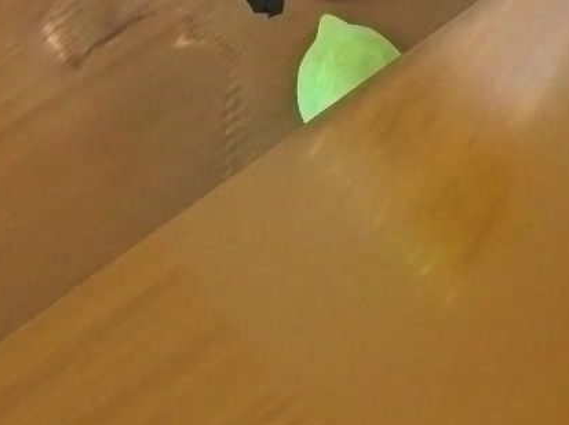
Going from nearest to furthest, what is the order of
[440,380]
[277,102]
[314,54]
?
[440,380], [314,54], [277,102]

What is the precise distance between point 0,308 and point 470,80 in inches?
8.78

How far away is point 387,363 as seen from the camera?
0.34 m

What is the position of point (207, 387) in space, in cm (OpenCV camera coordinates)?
(-2.1, 4.8, 33.9)

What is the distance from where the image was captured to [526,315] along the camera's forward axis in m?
0.33

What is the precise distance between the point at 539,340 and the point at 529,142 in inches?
2.17

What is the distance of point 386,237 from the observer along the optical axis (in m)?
0.34

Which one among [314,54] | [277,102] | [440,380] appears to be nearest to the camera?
[440,380]

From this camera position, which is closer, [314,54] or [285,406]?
[285,406]

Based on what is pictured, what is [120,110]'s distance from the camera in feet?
1.61

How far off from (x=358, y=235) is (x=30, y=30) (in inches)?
8.54

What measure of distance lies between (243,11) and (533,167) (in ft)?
0.61

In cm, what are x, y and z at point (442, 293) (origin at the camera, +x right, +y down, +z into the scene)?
(4.3, 2.2, 33.7)

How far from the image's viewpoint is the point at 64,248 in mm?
481

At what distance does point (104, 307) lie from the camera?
34.6 cm

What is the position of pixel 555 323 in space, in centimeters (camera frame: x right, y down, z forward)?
(7.3, 3.0, 33.2)

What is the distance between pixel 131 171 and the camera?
0.48m

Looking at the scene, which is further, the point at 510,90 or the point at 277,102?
the point at 277,102

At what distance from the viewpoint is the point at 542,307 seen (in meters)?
0.33

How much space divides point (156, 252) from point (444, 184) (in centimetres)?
8.3

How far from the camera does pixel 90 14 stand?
1.638ft

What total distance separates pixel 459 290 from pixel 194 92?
0.611ft

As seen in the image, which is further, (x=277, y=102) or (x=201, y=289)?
(x=277, y=102)
